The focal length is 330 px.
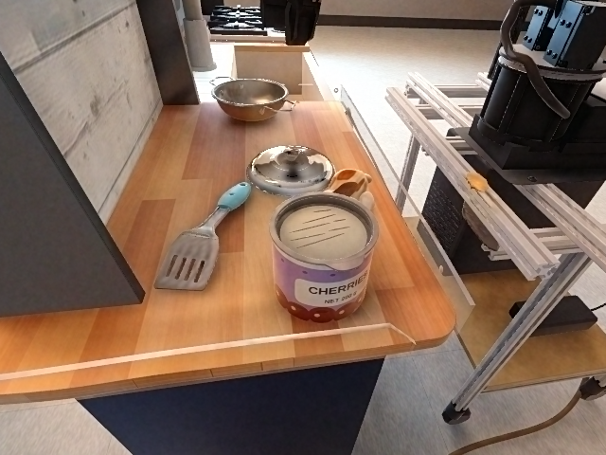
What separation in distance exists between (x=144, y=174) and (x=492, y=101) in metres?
0.370

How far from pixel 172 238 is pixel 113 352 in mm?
94

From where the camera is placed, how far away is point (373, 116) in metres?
1.763

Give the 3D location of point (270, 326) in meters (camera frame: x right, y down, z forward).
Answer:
(-0.020, 0.061, 0.205)

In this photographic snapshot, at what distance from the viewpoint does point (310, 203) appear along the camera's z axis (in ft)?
0.723

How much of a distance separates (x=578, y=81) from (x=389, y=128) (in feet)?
4.684

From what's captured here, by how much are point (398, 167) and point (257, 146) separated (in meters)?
1.099

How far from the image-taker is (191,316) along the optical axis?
211 mm

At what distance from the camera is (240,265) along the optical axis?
242 mm

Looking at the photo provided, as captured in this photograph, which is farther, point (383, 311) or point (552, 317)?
point (552, 317)

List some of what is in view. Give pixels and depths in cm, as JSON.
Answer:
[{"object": "silver pan", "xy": [250, 102], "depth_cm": 46.6}, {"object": "silver pot lid", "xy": [286, 168], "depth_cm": 31.9}, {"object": "slotted spatula", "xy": [204, 235], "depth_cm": 23.9}]

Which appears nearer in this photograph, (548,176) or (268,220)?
(268,220)

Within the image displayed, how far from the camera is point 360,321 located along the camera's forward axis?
8.18 inches

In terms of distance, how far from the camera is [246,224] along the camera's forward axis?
0.277 metres

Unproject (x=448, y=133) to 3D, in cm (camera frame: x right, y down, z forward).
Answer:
(28.5, -18.5, 63.6)

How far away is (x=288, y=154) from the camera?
1.052 feet

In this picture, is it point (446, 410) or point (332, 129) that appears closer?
point (332, 129)

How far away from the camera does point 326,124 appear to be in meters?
0.427
